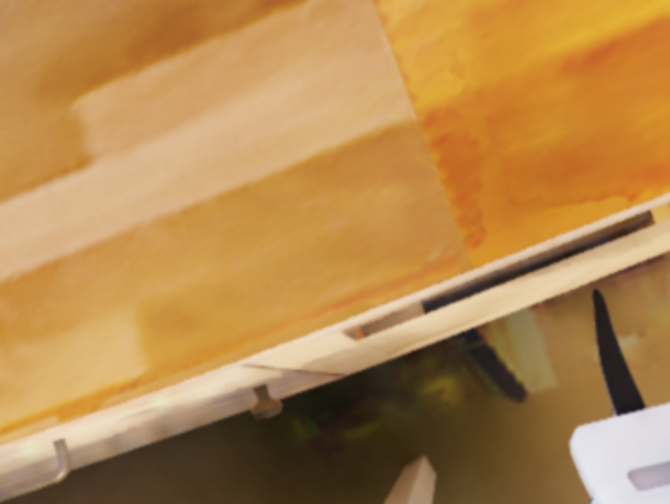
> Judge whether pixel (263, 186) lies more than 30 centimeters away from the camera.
Yes
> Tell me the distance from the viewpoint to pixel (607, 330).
71.6 centimeters
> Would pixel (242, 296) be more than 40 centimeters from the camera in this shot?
Yes
